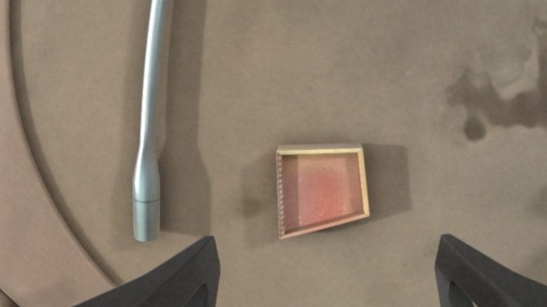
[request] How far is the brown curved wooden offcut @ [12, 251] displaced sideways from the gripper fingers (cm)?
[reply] left: 19.8 cm
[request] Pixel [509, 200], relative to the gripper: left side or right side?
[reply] right
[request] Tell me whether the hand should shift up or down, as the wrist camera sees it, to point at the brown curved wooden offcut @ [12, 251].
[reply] down
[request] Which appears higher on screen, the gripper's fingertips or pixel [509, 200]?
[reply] pixel [509, 200]
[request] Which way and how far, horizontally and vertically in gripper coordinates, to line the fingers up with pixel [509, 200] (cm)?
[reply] right: 9.6 cm, down: 2.8 cm
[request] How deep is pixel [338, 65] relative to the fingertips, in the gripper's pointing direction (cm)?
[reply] 8.4 cm
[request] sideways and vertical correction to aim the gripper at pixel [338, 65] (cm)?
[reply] right: 0.6 cm, up: 3.6 cm
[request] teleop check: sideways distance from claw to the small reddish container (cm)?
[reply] left: 0.4 cm
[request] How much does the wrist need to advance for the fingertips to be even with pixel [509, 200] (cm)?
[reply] 6.6 cm
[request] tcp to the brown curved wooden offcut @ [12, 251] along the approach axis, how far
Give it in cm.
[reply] 5.1 cm
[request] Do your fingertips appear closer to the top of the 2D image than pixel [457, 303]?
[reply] yes
